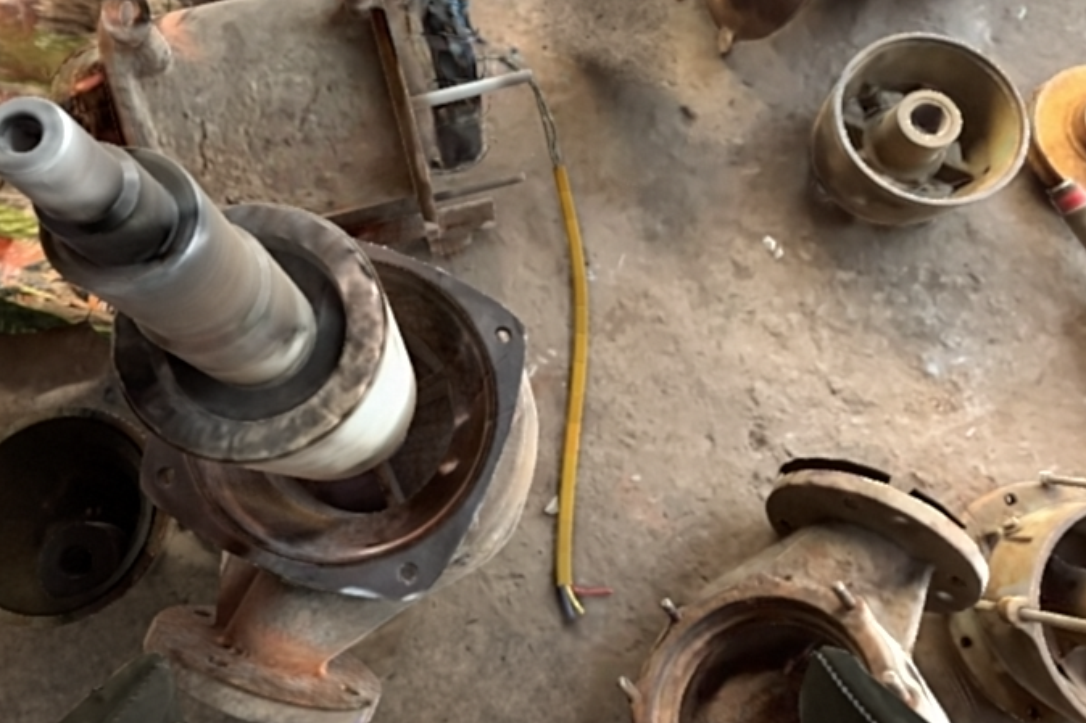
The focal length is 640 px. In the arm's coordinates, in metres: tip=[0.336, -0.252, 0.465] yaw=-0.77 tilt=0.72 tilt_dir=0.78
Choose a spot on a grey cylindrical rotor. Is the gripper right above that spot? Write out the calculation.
Grey cylindrical rotor: at (271, 348)
Going straight down, the gripper lands at: (477, 541)
Offset right in the picture ≈ -0.070 m
Offset up in the picture ≈ 0.077 m
Picture right, in the arm's axes = (cos(yaw), sin(yaw)) = (cos(-0.77), sin(-0.77)) = (0.718, -0.696)
Picture up, in the arm's axes = (-sin(yaw), cos(yaw)) = (0.696, 0.718)
Move = offset right * picture right + offset up * picture up = -0.070 * (0.718, -0.696) + 0.077 * (0.696, 0.718) = (0.003, 0.104) m
Goal = tip + move = (0.336, -0.252) + (0.003, 0.104) = (0.339, -0.148) m
Length of the move = sqrt(0.003^2 + 0.104^2) = 0.104 m
Lined up (within 0.02 m)? 0.104 >= 0.02, so no
